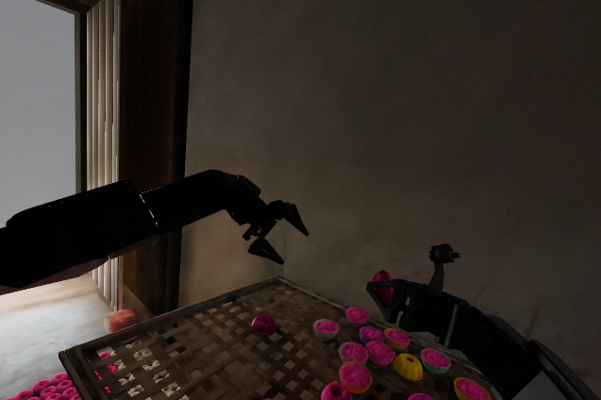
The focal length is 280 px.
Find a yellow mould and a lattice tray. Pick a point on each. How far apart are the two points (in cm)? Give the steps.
Yellow mould: at (406, 365), depth ≈ 60.0 cm
Lattice tray: at (79, 362), depth ≈ 52.8 cm
Difference across the image ≈ 63.0 cm
Depth difference = 60.0 - 52.8 = 7.2 cm
Total distance = √(difference across the image² + depth difference²) = √(63.0² + 7.2²) = 63.4 cm
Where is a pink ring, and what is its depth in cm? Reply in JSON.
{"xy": [339, 395], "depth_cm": 51.7}
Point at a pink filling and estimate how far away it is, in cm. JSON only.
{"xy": [357, 354], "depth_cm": 60.9}
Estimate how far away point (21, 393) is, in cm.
119.1
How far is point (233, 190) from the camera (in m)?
0.572
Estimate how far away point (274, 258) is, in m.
0.608
